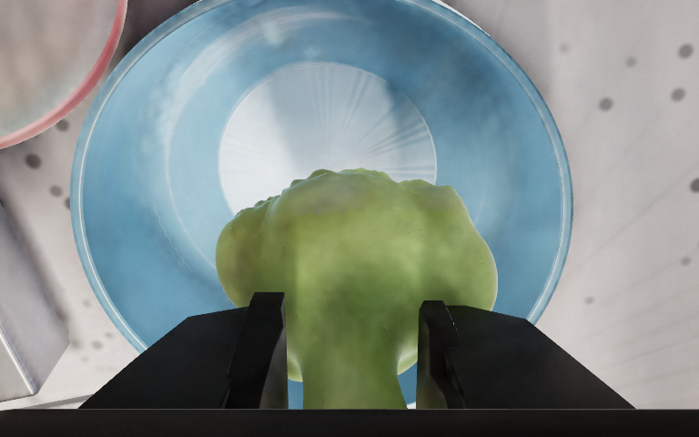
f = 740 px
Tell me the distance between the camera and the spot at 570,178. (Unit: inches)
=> 4.3
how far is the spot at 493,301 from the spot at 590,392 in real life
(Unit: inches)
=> 1.2
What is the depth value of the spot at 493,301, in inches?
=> 3.9
